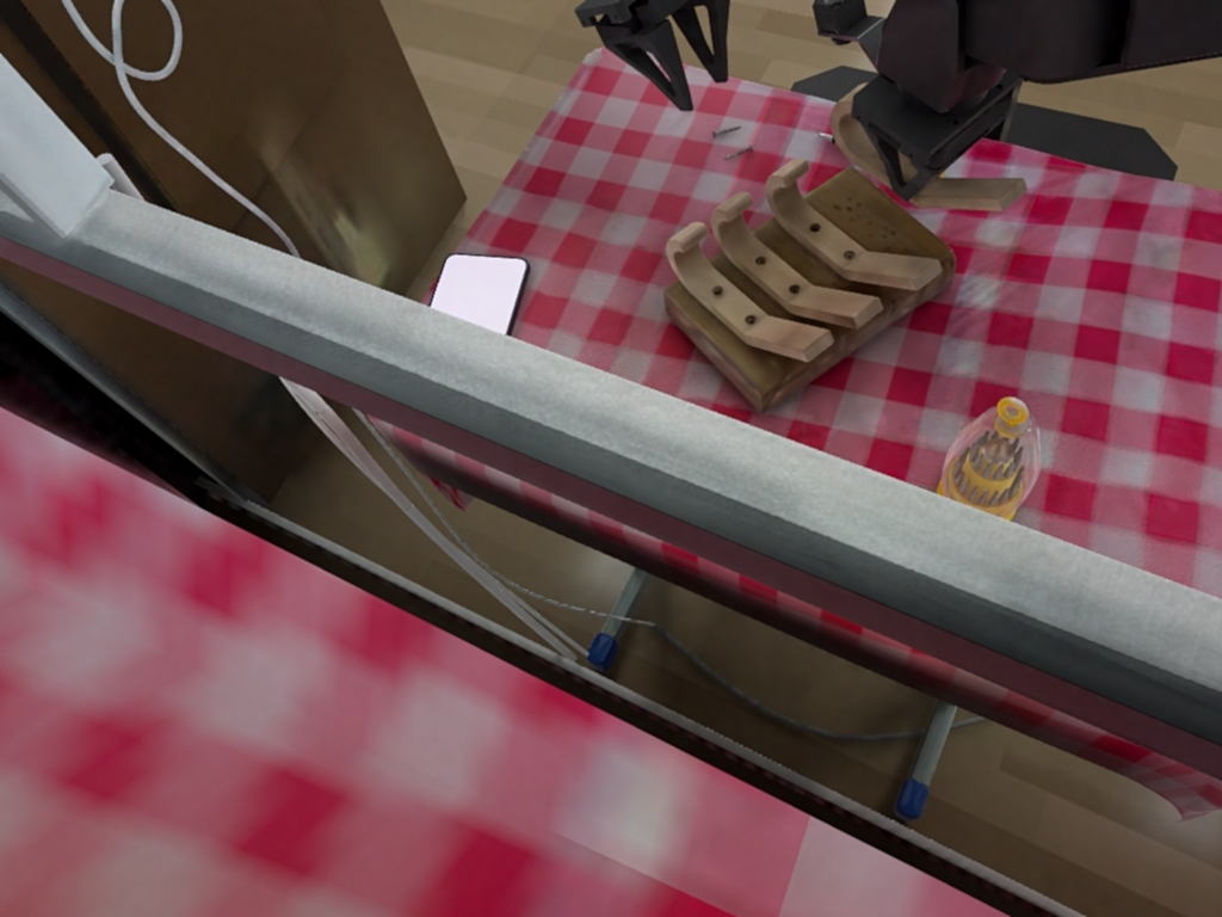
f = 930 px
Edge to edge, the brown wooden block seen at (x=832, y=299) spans 0.19 m.
